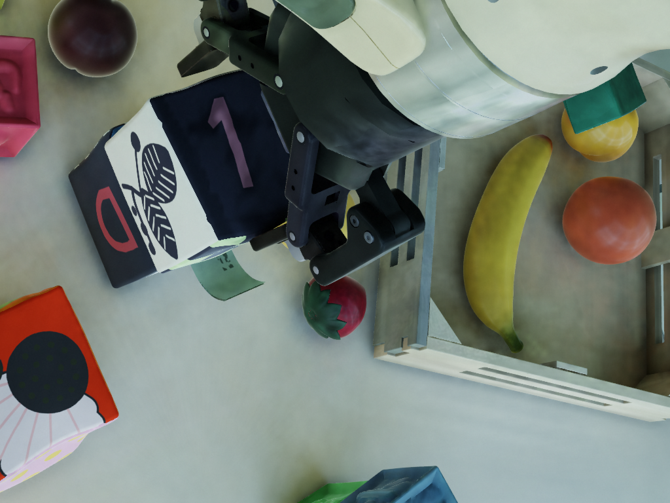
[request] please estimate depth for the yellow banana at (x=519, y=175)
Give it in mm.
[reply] Its depth is about 746mm.
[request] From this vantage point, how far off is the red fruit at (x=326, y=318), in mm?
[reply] 634mm or so.
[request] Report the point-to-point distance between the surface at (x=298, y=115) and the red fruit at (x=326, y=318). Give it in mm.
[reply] 279mm or so.
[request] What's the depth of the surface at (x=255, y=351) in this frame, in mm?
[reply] About 640mm from the camera.
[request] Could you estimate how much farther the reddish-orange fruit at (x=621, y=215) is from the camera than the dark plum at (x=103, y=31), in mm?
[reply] Something like 175mm.
